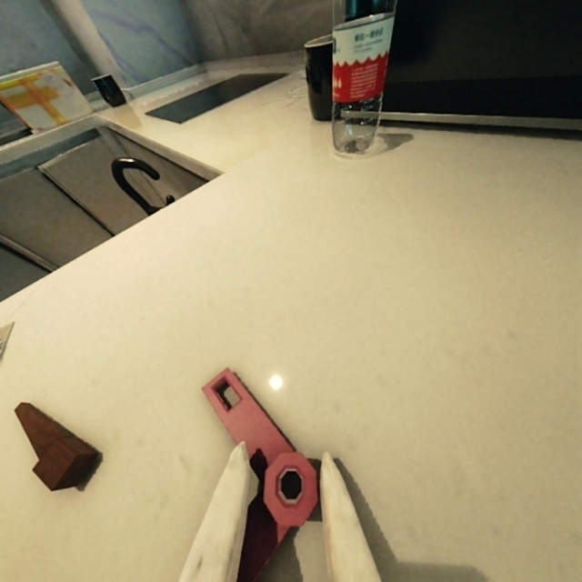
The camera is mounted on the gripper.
* **farther from viewpoint the white rectangular box at column 43, row 97 vs the bell crank at column 264, row 444:** The white rectangular box
* **camera range to the brown tapered bar at column 62, row 473:** 0.11m
* **estimated depth of the black cup at column 112, row 95:** 0.93m
* **3D dist the clear water bottle at column 358, row 65 to the bell crank at column 264, row 444:** 0.36m
* **camera depth of the clear water bottle at column 358, row 65:** 0.22m
* **direct distance the white rectangular box at column 43, row 97–the black cup at column 112, row 95:** 0.26m
* **the spot at column 290, row 329 z-depth:** 0.15m
* **Euclidean the spot at column 483, row 190–the brown tapered bar at column 62, row 473:** 0.39m
